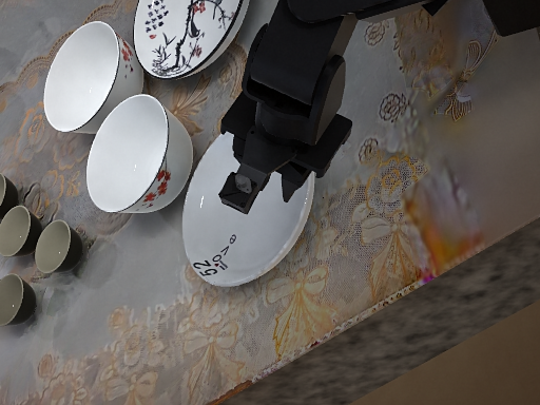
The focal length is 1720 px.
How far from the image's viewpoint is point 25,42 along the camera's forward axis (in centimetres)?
214.1

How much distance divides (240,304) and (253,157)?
10.30 inches

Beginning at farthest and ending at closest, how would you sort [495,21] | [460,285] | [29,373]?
[29,373] > [460,285] > [495,21]

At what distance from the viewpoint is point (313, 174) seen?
164.7 centimetres

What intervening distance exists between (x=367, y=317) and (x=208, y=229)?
0.237 meters

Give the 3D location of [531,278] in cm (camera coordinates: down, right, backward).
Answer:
(7.0, 23.9, -156.8)

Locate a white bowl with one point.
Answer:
(151, 152)

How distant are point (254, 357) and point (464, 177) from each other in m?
0.285

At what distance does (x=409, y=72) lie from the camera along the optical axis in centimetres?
162.7

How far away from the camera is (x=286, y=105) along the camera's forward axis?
1.456 meters

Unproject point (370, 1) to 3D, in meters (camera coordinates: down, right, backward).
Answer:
(-0.162, 0.081, -1.386)

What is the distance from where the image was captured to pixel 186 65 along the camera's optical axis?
186.7 cm

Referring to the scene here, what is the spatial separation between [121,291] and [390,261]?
388 mm

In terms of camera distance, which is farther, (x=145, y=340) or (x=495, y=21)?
(x=145, y=340)

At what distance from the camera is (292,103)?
1.458m

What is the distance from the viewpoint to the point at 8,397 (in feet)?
6.351

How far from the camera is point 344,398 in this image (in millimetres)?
1727

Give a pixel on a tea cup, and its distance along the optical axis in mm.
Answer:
(55, 245), 1934 mm

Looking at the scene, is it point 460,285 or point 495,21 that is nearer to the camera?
point 495,21
